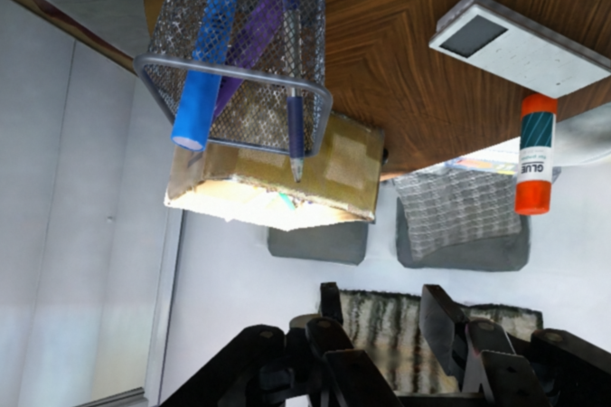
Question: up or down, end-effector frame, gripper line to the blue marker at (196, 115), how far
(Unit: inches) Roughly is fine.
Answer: up: 3 inches

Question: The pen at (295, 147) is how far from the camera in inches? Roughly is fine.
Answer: approx. 10 inches

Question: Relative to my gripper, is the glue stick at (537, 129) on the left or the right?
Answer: right

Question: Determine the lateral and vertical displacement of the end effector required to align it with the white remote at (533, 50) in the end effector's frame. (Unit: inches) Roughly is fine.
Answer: right: 5 inches; up: 5 inches

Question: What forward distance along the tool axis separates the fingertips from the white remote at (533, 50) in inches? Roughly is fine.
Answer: approx. 5 inches

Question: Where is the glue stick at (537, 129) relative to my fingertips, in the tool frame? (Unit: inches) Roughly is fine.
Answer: right: 7 inches; up: 3 inches; forward: 7 inches

